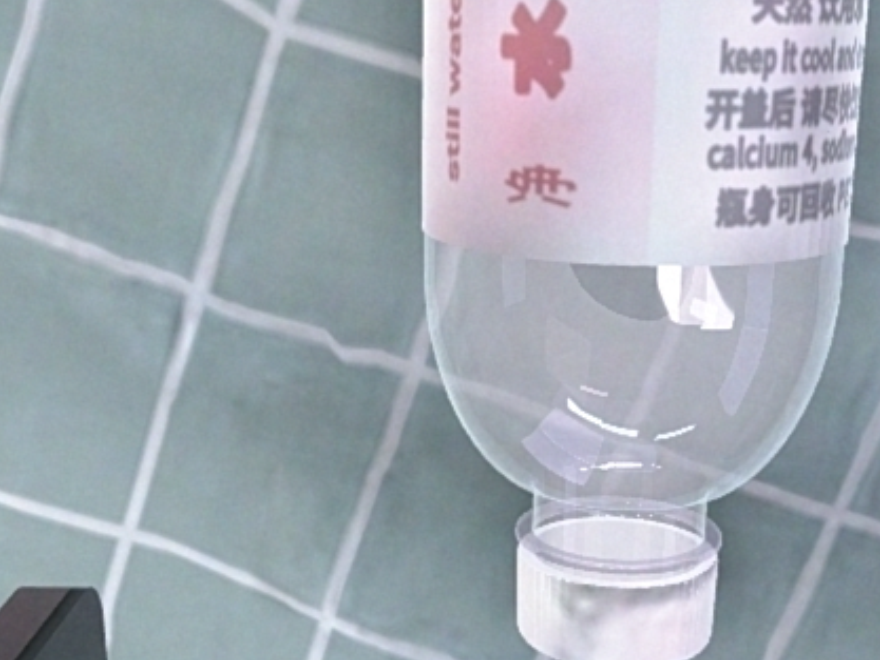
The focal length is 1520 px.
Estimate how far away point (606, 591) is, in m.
0.218
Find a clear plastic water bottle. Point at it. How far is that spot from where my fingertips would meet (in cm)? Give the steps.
Where the fingertips would meet: at (544, 656), depth ≈ 15.2 cm
Clear plastic water bottle: at (689, 319), depth ≈ 19.2 cm
Ahead = object depth − fingertip depth = 19.2 − 15.2 = 4.0 cm
Right of the fingertips ≈ 2.0 cm
Down from the fingertips ≈ -3.7 cm
Straight-line distance = √(ahead² + right² + down²) = √(4.0² + 2.0² + (-3.7)²) = 5.8 cm
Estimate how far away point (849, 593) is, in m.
0.264
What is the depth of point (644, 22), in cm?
18.1
